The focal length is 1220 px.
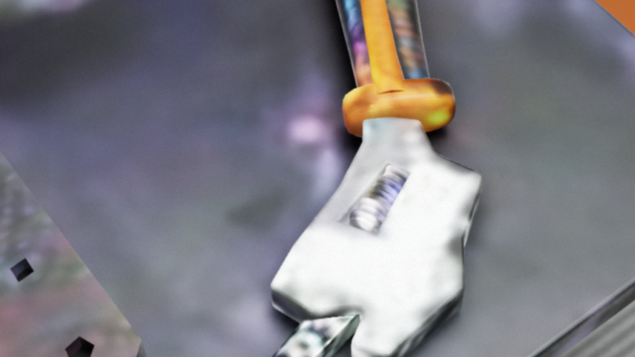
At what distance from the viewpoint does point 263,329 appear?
28.4cm

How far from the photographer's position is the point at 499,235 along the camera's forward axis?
0.296m

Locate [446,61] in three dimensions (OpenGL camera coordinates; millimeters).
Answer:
(34, 31, -324)

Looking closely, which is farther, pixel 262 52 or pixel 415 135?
pixel 262 52

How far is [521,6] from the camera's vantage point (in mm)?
334

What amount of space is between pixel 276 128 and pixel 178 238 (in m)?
0.039

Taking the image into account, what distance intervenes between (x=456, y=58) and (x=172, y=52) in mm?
76

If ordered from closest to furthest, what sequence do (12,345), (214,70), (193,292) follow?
(12,345) < (193,292) < (214,70)

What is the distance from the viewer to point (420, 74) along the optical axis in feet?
1.000

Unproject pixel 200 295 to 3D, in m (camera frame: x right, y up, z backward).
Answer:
(-0.028, -0.028, -0.289)

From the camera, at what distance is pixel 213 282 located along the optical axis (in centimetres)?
29.1

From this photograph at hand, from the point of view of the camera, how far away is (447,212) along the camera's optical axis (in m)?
0.287

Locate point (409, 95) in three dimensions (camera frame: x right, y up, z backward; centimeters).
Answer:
(2.2, 2.0, -29.9)

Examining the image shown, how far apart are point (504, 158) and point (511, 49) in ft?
0.115

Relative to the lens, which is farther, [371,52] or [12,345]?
[371,52]

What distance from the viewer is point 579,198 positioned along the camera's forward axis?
0.301m

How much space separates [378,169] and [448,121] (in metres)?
0.025

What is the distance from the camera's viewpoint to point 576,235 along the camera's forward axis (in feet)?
0.970

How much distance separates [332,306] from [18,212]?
7.8 cm

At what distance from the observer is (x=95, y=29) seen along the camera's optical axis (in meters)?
0.333

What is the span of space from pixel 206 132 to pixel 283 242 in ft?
0.126

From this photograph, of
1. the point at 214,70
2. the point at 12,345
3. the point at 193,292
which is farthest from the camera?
the point at 214,70

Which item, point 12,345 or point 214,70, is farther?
point 214,70
